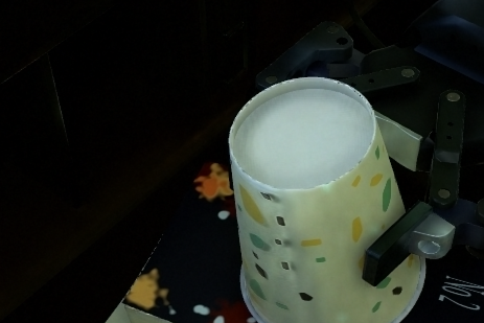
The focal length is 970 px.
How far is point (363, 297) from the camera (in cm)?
42.9
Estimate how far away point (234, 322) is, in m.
0.478
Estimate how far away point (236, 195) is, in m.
0.408
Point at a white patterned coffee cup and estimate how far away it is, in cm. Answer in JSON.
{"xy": [326, 194], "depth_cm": 37.4}
